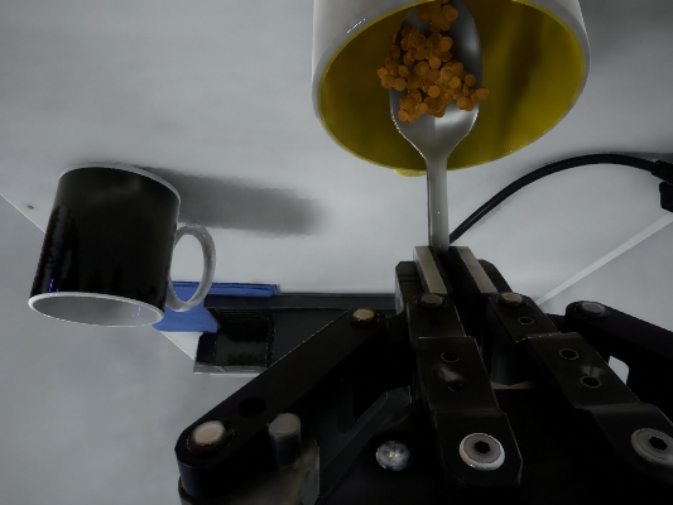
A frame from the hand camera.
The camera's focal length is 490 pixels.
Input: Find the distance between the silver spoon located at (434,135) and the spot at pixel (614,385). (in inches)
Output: 4.2 in
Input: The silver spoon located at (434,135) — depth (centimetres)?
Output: 16.8 cm
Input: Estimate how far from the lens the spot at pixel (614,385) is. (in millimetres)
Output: 86 mm
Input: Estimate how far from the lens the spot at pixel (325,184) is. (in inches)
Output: 15.2 in
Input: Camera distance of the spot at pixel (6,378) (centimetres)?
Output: 128.7 cm
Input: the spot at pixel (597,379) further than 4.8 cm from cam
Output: yes
